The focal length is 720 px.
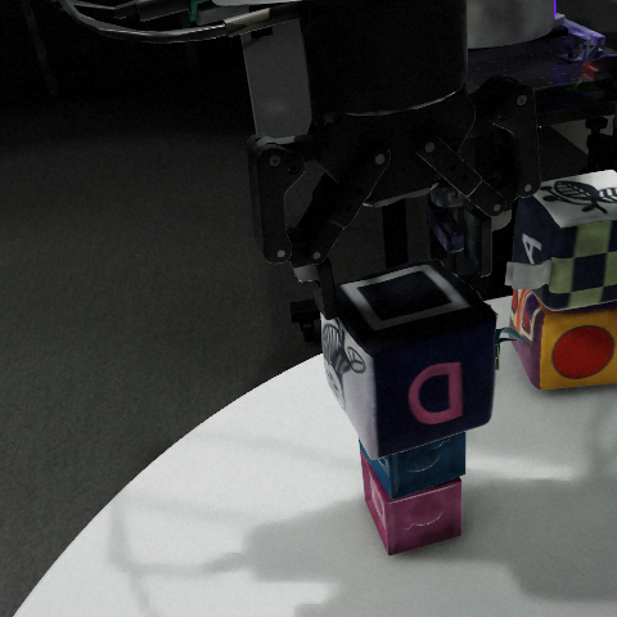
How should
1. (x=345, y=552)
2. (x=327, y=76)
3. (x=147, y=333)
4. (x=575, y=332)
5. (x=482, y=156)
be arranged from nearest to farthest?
(x=327, y=76)
(x=345, y=552)
(x=575, y=332)
(x=482, y=156)
(x=147, y=333)

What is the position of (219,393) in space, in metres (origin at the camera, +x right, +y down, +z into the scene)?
(-0.235, 0.225, 1.882)

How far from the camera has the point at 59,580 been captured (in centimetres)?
50.1

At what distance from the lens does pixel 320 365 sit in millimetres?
681

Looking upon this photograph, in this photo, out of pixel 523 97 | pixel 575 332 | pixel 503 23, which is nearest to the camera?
pixel 523 97

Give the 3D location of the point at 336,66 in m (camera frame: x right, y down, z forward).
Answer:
(0.012, -0.104, 0.316)

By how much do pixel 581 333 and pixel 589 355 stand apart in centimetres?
2.4

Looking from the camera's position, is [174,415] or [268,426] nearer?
[268,426]

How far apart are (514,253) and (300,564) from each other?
1.010ft

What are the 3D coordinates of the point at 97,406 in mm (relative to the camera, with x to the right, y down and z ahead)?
(-564, 262, 1903)

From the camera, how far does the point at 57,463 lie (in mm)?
1729

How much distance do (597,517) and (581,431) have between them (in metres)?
0.088

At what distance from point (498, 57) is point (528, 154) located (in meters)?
0.633

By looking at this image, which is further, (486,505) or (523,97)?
(486,505)

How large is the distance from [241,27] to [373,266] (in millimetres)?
2054

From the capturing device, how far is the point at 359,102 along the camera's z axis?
1.048ft

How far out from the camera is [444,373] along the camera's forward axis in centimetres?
39.0

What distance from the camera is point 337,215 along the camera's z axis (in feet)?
1.171

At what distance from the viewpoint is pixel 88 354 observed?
2.130m

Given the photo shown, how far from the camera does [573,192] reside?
0.563 meters

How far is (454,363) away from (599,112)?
0.533 m

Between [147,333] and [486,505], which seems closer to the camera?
[486,505]

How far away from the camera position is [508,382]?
628 mm
